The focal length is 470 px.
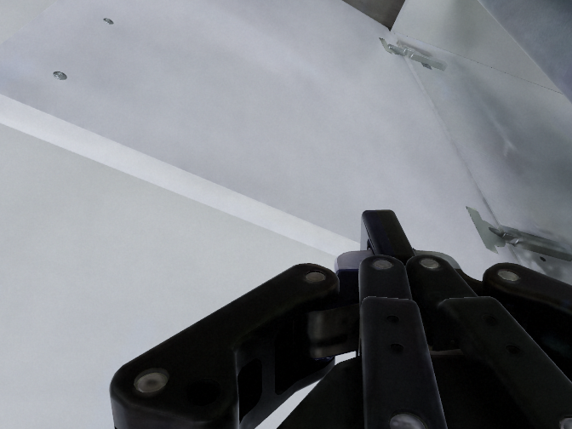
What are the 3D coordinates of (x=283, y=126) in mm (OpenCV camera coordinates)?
(-2, -74, 391)

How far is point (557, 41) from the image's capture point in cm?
51.3

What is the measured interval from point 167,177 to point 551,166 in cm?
57.8

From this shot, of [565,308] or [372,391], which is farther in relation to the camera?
[565,308]

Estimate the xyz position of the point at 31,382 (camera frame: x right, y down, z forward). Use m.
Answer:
(-0.137, 0.090, 0.269)

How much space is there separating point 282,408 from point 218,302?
0.085 meters

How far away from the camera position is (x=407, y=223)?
38.2 cm

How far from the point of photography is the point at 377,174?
41.7cm

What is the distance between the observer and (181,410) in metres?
0.081

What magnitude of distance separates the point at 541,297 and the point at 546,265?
39.4cm

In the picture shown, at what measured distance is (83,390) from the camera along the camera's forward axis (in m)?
0.275

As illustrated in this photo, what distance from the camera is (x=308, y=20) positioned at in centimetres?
66.3

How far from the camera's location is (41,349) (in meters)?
0.283

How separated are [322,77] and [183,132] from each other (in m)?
0.255

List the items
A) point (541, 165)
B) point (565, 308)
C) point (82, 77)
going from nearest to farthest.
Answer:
point (565, 308) → point (82, 77) → point (541, 165)

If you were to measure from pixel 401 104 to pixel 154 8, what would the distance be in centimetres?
32.7

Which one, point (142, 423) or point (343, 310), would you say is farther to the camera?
point (343, 310)

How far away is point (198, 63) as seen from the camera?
1.290 feet

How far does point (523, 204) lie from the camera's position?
0.533 m

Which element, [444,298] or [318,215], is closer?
[444,298]

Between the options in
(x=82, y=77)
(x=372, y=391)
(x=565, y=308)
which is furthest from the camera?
(x=82, y=77)

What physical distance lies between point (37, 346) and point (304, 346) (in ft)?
0.730

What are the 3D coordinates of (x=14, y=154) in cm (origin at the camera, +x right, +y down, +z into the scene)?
(-21.8, -4.9, 38.5)
